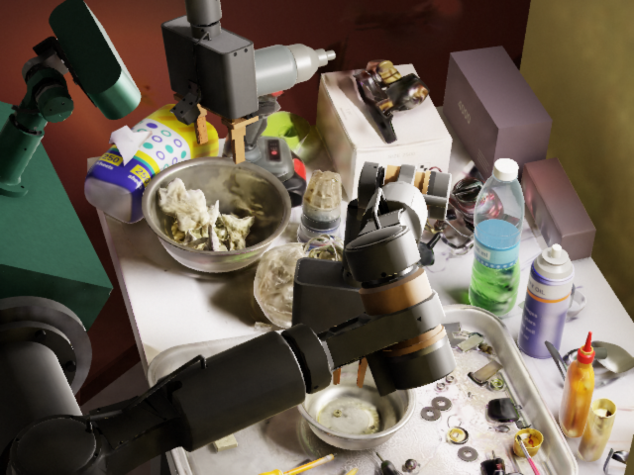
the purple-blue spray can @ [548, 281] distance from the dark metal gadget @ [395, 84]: 0.44m
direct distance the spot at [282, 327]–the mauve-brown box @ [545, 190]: 0.42m
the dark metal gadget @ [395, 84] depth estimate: 2.87m
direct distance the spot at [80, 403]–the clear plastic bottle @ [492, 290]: 0.61m
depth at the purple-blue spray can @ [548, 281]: 2.56m
